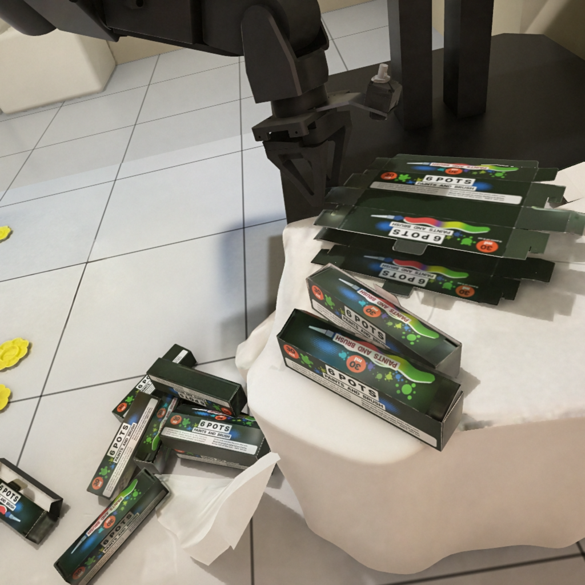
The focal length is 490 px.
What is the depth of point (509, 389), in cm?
40.0
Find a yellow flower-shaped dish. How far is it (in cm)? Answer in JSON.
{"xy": [16, 350], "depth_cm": 102.3}
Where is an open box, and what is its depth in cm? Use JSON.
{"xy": [35, 513], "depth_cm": 70.6}
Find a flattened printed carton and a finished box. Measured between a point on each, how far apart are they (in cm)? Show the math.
Flattened printed carton: pixel (440, 201), depth: about 48.6 cm
Finished box: pixel (365, 365), depth: about 38.9 cm
Gap in the image plane: about 17.4 cm
Depth gap = 48.6 - 38.9 = 9.7 cm
Total distance = sqrt(gap in the image plane^2 + depth gap^2) = sqrt(17.4^2 + 9.7^2) = 19.9 cm
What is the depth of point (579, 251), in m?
0.493
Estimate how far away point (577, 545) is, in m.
0.574
